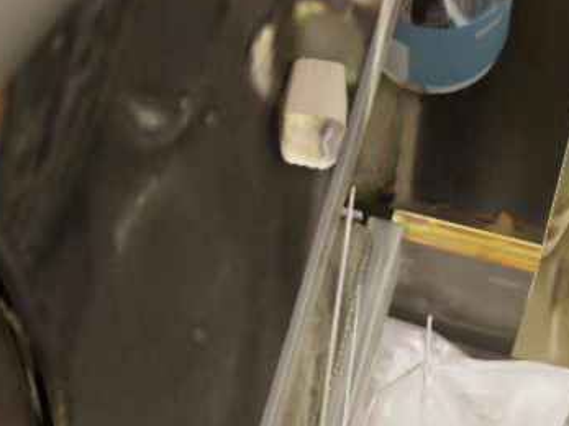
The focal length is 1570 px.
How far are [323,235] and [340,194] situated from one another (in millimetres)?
18

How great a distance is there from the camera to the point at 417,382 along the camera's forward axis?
87.7 cm

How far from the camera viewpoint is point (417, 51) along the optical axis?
2.704ft

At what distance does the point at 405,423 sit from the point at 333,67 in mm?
341

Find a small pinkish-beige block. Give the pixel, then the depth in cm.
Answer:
[322,84], 58.1 cm

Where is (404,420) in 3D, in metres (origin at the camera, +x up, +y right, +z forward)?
(-0.116, 0.067, 0.874)

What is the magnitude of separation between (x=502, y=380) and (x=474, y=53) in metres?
0.26

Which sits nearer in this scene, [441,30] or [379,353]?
[441,30]

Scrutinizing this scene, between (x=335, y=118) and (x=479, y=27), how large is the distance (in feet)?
0.81

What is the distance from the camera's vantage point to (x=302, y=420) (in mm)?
826

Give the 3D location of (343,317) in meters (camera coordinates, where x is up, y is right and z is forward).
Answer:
(-0.056, 0.032, 0.839)

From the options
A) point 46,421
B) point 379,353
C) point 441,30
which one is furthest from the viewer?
point 379,353

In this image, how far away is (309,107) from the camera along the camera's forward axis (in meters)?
0.57

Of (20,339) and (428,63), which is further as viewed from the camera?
(428,63)

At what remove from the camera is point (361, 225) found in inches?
33.54

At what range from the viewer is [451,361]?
3.279ft

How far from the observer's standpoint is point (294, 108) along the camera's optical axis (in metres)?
0.57

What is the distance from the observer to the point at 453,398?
992 millimetres
